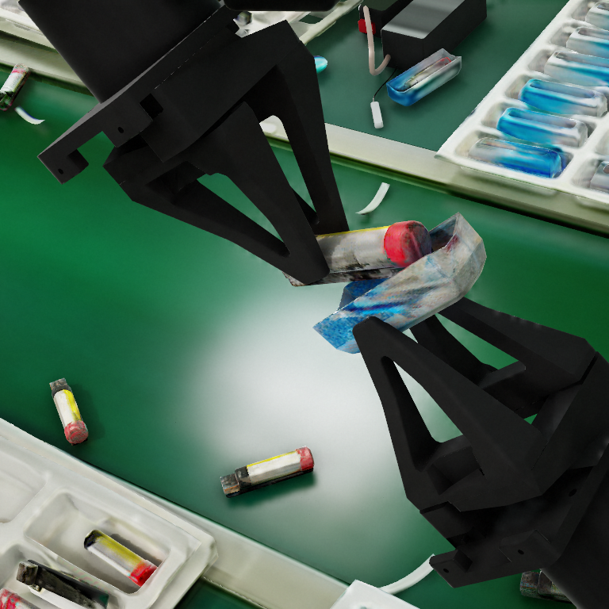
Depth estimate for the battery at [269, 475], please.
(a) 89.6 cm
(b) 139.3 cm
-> (a)
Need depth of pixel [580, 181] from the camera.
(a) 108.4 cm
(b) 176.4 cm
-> (a)
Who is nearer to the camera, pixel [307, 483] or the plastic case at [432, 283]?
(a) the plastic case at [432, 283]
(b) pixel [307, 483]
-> (a)
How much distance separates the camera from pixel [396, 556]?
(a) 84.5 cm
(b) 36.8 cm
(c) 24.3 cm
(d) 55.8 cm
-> (a)
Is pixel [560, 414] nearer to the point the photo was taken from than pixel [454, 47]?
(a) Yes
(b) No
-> (a)
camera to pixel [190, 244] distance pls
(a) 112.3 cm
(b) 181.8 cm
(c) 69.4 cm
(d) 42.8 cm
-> (a)
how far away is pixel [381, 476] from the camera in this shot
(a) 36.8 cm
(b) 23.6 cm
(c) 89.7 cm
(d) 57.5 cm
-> (c)
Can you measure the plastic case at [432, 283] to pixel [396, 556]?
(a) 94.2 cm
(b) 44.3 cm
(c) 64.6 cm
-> (b)
